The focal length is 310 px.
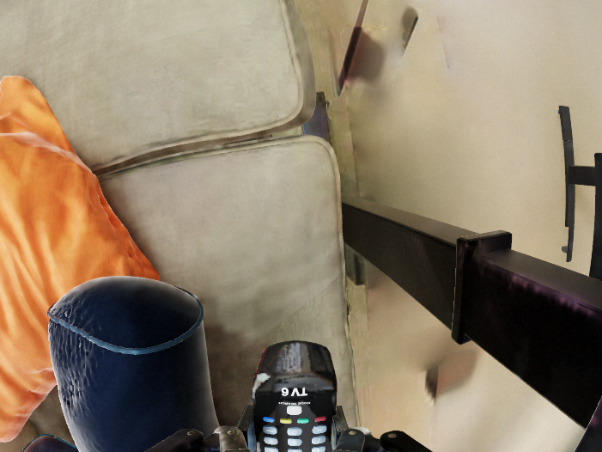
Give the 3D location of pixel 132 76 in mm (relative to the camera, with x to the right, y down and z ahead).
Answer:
(-191, -169, 287)

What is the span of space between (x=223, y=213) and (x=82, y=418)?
0.808 ft

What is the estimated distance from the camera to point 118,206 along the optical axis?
310 mm

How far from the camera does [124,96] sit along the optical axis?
0.950 feet

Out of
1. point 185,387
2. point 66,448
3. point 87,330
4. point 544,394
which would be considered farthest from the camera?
point 66,448

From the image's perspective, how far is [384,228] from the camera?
0.36 metres

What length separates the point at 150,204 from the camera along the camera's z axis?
0.32 meters

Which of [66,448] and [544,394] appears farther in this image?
[66,448]

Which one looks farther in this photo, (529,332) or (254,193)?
(254,193)

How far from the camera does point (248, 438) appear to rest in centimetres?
13.3

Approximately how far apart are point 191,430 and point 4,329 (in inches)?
9.75

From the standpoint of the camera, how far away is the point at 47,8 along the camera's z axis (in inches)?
9.42

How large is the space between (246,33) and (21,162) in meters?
0.28

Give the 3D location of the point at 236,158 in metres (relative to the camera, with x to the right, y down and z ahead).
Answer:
(-0.071, -0.074, 0.329)

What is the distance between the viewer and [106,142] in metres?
0.30

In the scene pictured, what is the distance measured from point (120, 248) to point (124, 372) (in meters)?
0.15

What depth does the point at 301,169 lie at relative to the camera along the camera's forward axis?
34.9cm

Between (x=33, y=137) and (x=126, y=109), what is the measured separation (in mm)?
118

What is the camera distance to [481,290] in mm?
187

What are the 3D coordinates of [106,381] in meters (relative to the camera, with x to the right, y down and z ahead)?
(-0.126, 0.100, 0.155)

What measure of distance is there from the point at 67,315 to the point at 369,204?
1.395ft

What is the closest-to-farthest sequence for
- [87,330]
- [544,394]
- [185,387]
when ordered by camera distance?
[544,394]
[87,330]
[185,387]

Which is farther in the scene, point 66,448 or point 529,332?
point 66,448
